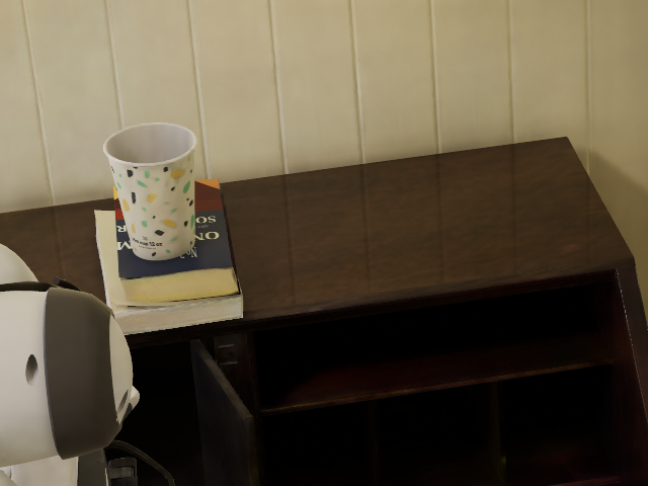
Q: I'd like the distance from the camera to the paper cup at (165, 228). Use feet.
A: 7.0 feet.
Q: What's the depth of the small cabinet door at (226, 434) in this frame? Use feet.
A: 7.0 feet.
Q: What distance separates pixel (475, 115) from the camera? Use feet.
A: 8.0 feet.
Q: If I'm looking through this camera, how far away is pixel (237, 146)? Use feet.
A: 7.9 feet.
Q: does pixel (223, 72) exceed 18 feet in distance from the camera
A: No.
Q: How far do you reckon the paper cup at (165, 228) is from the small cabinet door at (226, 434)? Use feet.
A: 0.7 feet.
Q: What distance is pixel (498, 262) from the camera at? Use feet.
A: 7.3 feet.
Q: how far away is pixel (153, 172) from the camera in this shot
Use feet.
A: 6.9 feet.
